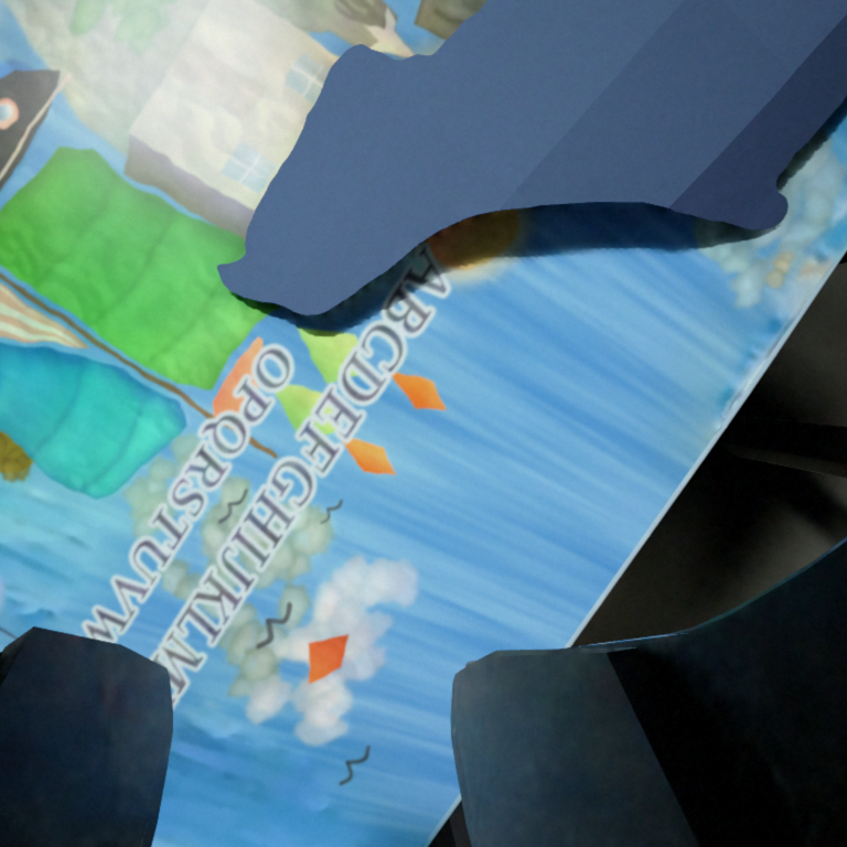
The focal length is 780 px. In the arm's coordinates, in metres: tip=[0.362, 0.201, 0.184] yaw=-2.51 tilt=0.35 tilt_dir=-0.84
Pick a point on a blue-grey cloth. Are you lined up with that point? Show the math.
Blue-grey cloth: pixel (713, 111)
Going straight down, the gripper lands at: (324, 478)
Error right in the picture ≈ 0.122 m
Error up in the picture ≈ 0.120 m
Picture right, in the arm's axes = (cos(yaw), sin(yaw)) = (cos(-2.51), sin(-2.51)) = (-0.807, -0.590)
Picture up, in the arm's axes = (-sin(yaw), cos(yaw)) = (0.590, -0.807)
Move = error right × picture right + error up × picture up = 0.122 × (-0.807, -0.590) + 0.120 × (0.590, -0.807) = (-0.028, -0.169) m
Goal = tip + move = (0.362, 0.201) + (-0.028, -0.169) = (0.334, 0.032) m
Length of the move = √((-0.028)² + (-0.169)²) = 0.171 m
Lined up (within 0.02 m)? 0.171 ≥ 0.02, so no
